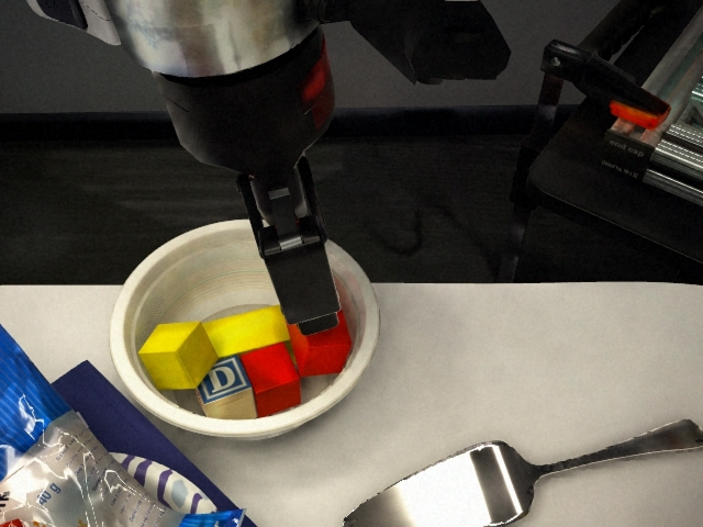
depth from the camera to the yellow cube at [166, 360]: 46.2 centimeters.
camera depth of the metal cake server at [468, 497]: 46.0 centimeters.
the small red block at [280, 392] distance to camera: 48.5 centimeters.
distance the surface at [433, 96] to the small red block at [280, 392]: 140.2 centimeters.
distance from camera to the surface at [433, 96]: 179.5 centimeters.
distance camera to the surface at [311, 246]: 34.6 centimeters.
